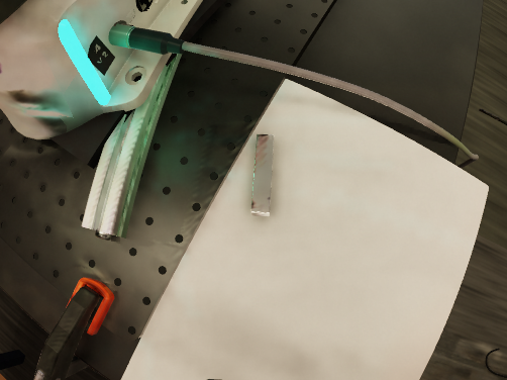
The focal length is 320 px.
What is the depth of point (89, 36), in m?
0.156
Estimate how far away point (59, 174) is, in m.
0.225
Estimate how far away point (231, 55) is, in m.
0.173
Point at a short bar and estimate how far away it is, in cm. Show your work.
Position in the image: (261, 196)
Endpoints: (259, 216), (266, 134)
Span in pixels = √((266 - 259)² + (216 - 134)²) = 82 px
Real span ≈ 5.9 cm
Distance = focal length · real span / span in pixels = 320 · 5.9 / 82 = 23.0 cm
